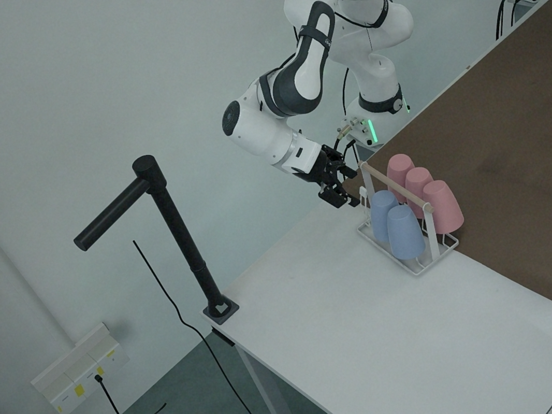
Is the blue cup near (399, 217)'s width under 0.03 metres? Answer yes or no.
no

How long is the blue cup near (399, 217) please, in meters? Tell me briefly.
around 0.12 metres

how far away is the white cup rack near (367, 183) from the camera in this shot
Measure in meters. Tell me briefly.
1.95 metres, roughly.

